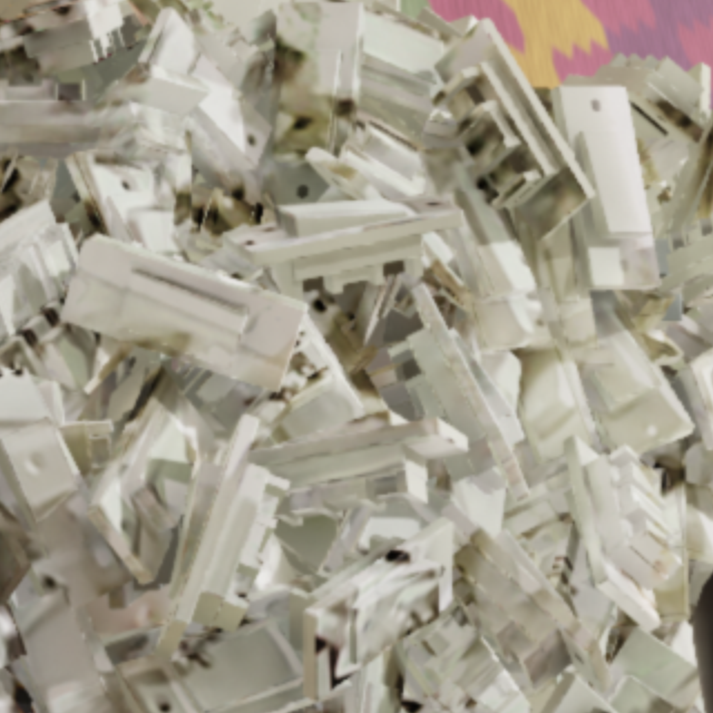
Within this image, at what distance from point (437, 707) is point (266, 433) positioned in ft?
0.26

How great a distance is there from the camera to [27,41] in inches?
36.87

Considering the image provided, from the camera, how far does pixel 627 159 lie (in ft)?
3.33

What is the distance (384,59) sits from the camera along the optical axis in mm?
1003

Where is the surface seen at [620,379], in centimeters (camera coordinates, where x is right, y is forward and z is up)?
(7.0, 100.4, -0.6)

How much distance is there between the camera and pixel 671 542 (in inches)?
39.63

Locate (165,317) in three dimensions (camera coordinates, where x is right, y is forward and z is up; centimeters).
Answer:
(-4.5, 89.9, 0.9)

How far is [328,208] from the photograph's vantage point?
3.060ft

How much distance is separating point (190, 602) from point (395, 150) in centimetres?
16.1

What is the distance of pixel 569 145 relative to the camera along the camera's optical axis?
100.9cm

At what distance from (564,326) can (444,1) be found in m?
0.39

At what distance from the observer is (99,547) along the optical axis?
2.863ft

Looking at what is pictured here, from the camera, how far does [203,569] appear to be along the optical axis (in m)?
0.86

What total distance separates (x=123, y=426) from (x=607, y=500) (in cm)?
14.1

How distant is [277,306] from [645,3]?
0.68 metres

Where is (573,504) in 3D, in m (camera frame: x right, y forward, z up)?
(0.056, 0.978, -0.038)

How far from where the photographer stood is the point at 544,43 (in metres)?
1.43

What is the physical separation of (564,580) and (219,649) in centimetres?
11.9
